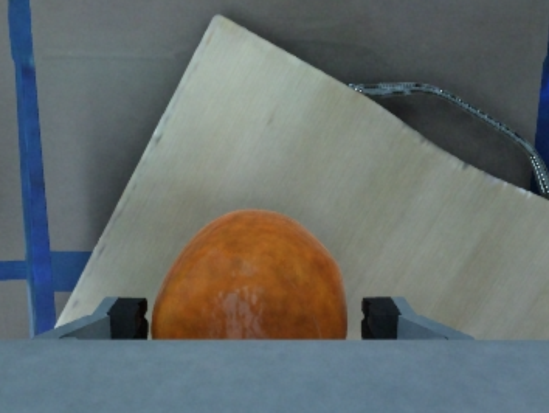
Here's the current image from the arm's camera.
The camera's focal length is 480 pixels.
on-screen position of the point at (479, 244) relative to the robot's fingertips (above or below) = above
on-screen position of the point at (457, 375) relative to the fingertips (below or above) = below
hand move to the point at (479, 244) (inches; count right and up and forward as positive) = (+4, +1, +2)
